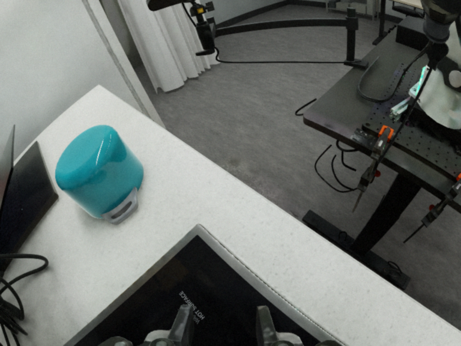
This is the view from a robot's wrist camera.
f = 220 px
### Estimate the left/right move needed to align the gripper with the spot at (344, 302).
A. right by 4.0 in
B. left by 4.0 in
A

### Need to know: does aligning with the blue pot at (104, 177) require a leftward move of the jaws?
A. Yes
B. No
A

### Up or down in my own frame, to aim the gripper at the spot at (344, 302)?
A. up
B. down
B

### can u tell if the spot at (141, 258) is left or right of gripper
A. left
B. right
A

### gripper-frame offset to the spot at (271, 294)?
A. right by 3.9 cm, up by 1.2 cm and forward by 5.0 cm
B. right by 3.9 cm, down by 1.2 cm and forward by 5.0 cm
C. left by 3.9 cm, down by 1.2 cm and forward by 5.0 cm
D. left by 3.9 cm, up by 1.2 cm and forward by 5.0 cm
B

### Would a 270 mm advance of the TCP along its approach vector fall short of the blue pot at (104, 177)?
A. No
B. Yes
A

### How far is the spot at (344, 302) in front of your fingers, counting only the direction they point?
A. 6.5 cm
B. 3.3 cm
B

